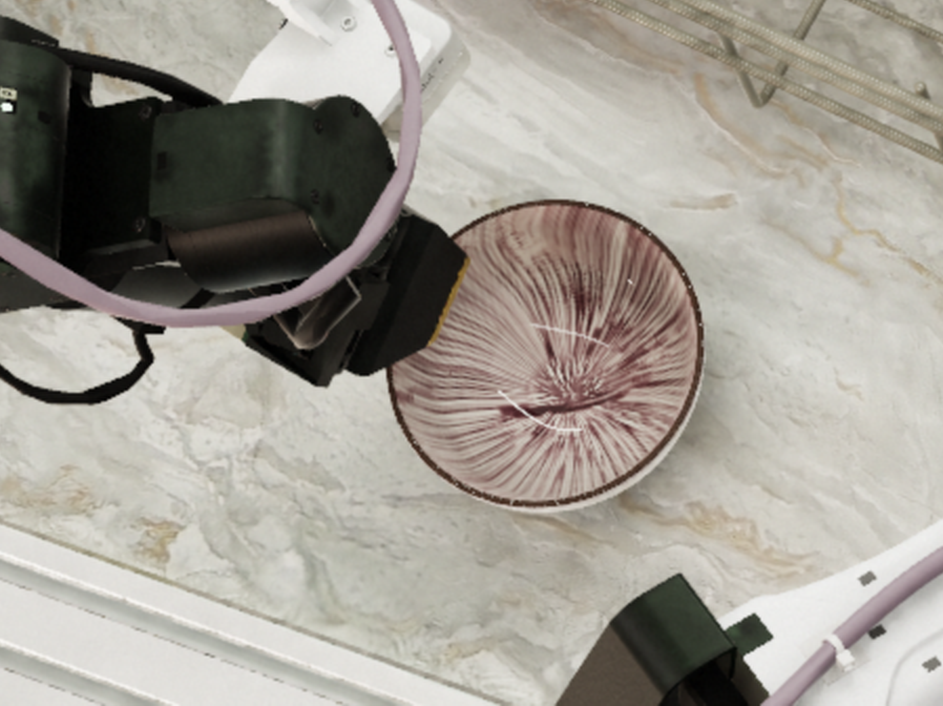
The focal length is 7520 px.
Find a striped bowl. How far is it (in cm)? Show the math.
Position in the image: (593, 389)
Edges: (486, 502), (623, 214)
Span in the image = √((623 − 486)² + (502 − 214)²) = 319 px
Physical span ≈ 11.3 cm
Depth = focal length × physical span ÷ span in the image = 7520 × 11.3 ÷ 319 = 266.4 cm
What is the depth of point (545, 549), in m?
2.69
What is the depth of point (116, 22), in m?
2.79
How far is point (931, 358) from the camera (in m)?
2.69
